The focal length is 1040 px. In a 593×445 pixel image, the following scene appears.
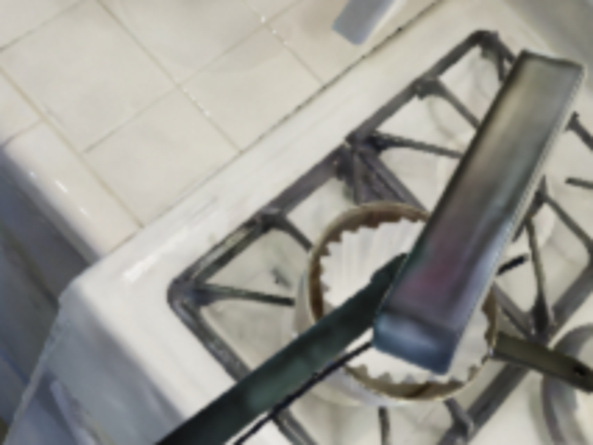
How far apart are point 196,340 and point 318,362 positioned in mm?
355

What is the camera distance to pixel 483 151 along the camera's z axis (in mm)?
439

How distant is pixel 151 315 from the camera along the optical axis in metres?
0.817

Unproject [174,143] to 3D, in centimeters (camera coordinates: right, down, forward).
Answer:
(-10.3, -6.7, 87.7)

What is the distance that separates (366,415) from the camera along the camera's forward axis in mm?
876

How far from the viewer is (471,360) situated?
80.9 cm

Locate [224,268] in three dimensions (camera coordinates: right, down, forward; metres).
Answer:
(-0.060, 0.038, 0.862)

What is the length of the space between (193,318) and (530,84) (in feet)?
1.400

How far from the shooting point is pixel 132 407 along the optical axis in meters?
0.830

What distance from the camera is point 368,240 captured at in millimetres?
820

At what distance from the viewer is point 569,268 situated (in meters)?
1.000

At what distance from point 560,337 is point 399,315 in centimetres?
58.5

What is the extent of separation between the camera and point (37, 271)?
0.987 m

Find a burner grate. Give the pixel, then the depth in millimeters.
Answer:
(193, 285), 813 millimeters
